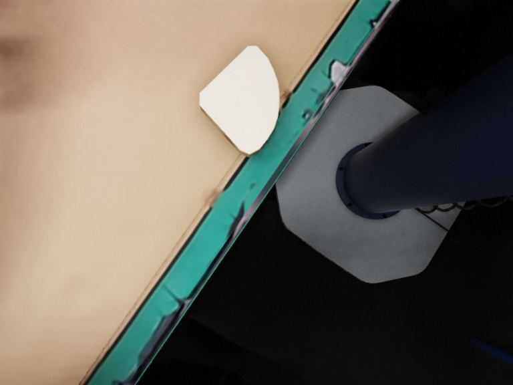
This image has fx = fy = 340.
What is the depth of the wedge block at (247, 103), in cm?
20.2
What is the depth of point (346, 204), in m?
0.924
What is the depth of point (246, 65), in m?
0.204
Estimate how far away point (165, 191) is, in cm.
20.5
